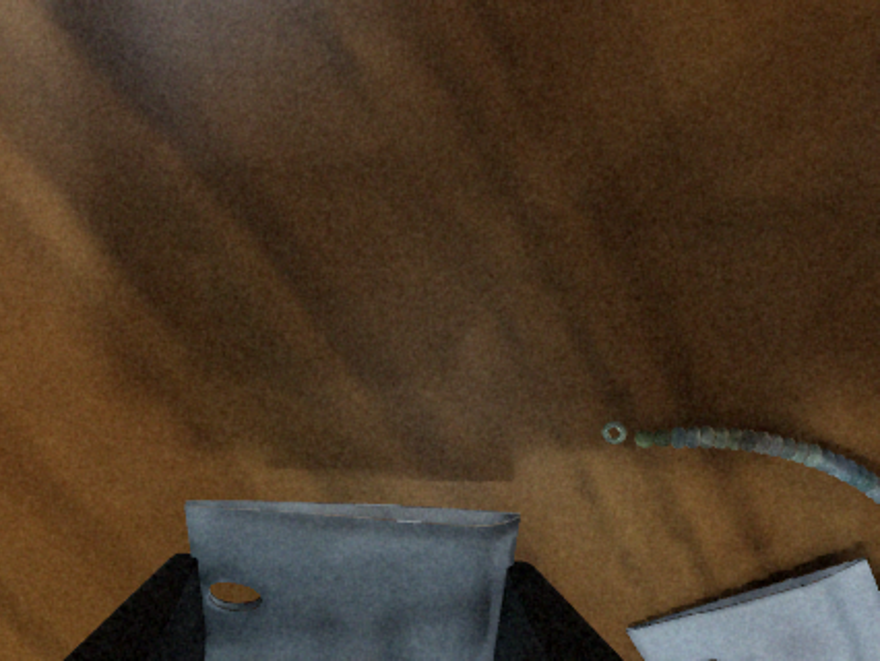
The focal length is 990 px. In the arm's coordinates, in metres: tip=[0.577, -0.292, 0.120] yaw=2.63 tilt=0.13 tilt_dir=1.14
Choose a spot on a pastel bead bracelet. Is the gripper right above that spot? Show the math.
Pastel bead bracelet: at (827, 459)
Where the gripper would land: (352, 429)
Offset right in the image ≈ 0.066 m
Offset up in the image ≈ -0.001 m
Image right, in the arm's axes = (cos(yaw), sin(yaw)) = (cos(2.63), sin(2.63)) = (-0.872, 0.490)
Image up, in the arm's axes = (-sin(yaw), cos(yaw)) = (-0.490, -0.872)
Move = offset right × image right + offset up × image up = 0.066 × (-0.872, 0.490) + (-0.001) × (-0.490, -0.872) = (-0.057, 0.033) m
Target = tip + move = (0.577, -0.292) + (-0.057, 0.033) = (0.520, -0.259) m
Distance to move = √((-0.057)² + 0.033²) = 0.066 m
Lined up (within 0.02 m)? 0.066 ≥ 0.02, so no
